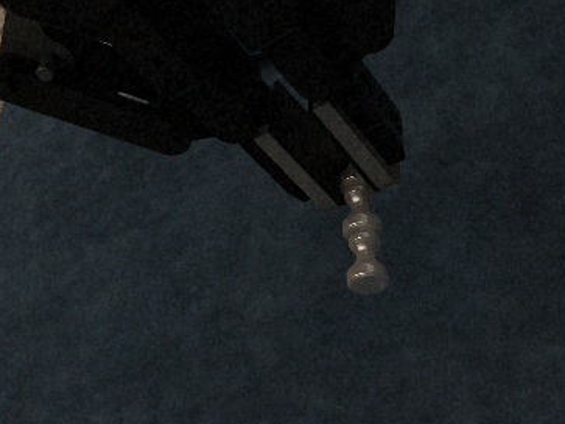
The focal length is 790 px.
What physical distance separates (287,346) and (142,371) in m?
0.08

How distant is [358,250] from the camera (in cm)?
22.0

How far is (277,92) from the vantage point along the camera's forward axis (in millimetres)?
226

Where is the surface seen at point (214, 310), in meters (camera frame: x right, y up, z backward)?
(-0.029, -0.041, -0.334)

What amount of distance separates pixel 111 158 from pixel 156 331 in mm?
133

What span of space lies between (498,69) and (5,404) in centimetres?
27.7

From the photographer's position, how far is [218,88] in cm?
20.4

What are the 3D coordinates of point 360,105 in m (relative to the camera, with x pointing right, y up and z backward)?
(0.020, 0.028, -0.212)

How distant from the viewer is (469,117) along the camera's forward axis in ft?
1.00

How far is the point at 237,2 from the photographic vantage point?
0.587ft

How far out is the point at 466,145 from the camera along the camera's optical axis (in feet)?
0.98

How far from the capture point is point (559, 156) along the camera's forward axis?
27.5 cm

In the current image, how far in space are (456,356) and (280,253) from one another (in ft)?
0.30

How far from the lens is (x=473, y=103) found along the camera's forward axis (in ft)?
1.01

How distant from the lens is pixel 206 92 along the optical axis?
0.673ft

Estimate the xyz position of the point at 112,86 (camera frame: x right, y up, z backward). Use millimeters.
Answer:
(-47, 35, -214)
